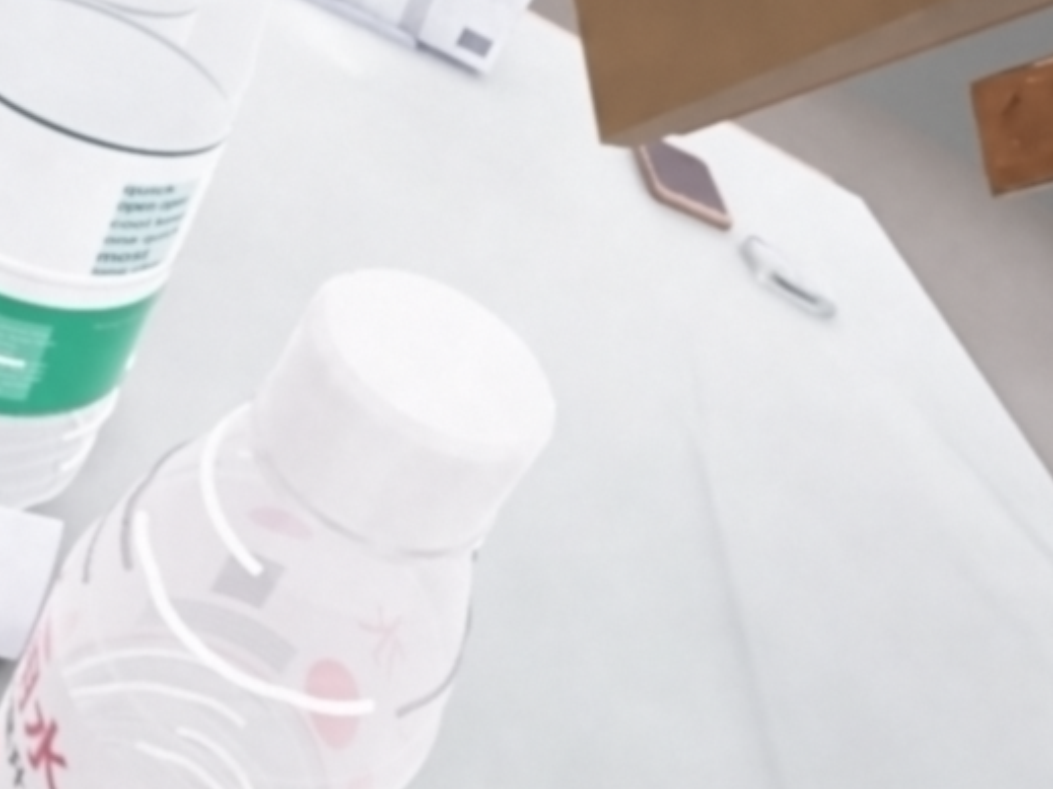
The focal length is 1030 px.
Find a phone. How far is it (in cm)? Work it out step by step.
Location: (676, 187)
Edge pixels: (635, 159), (725, 201)
Apparent size = √((725 − 635)² + (201 − 159)²) = 99 px
Physical size ≈ 8.0 cm
Distance = focal length × physical size ÷ apparent size = 1030 × 8.0 ÷ 99 = 83.2 cm
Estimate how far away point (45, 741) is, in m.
0.14
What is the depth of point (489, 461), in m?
0.12
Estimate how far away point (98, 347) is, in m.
0.25
